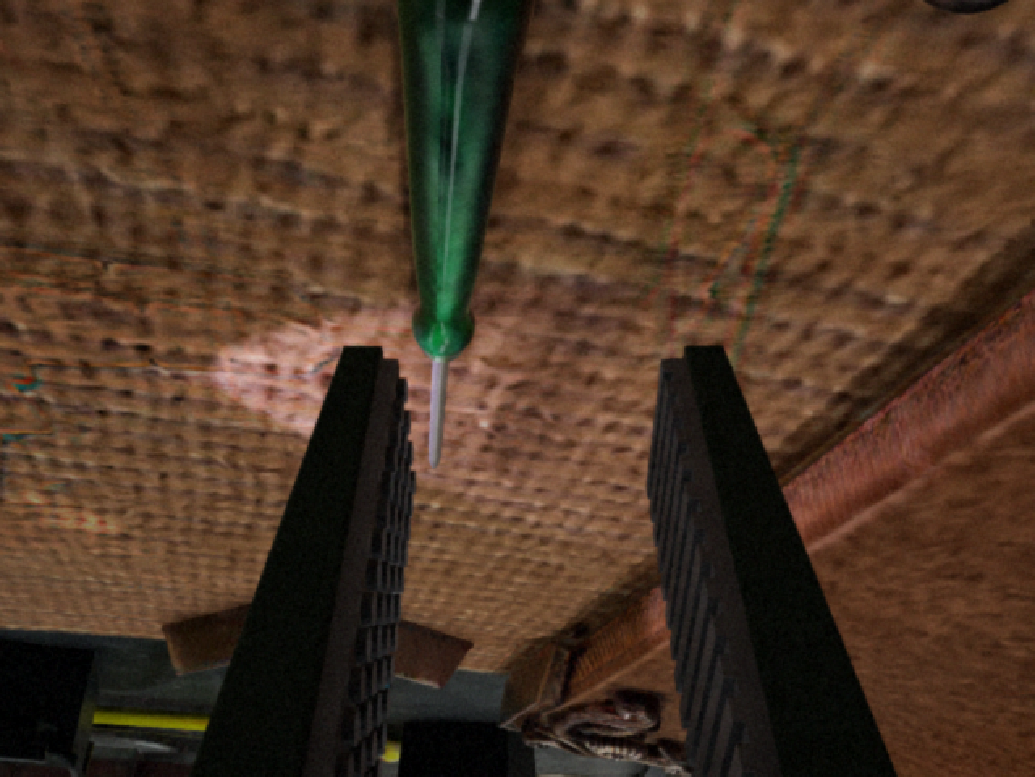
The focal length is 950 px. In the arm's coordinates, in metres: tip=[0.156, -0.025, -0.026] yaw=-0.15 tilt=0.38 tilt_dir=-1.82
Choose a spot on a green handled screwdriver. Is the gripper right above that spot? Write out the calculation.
Green handled screwdriver: pixel (442, 122)
Where the gripper would land: (546, 39)
Gap right in the image ≈ -0.015 m
Gap up in the image ≈ -0.001 m
Image right, in the arm's axes = (cos(yaw), sin(yaw)) = (cos(-0.15), sin(-0.15)) = (0.989, -0.149)
Image up, in the arm's axes = (-sin(yaw), cos(yaw)) = (0.149, 0.989)
Move = gap right * image right + gap up * image up = -0.015 * (0.989, -0.149) + (-0.001) * (0.149, 0.989) = (-0.015, 0.001) m
Target = tip + move = (0.156, -0.025) + (-0.015, 0.001) = (0.141, -0.024) m
Distance to move = sqrt((-0.015)^2 + 0.001^2) = 0.015 m
Lined up (within 0.02 m)? 0.015 < 0.02, so yes
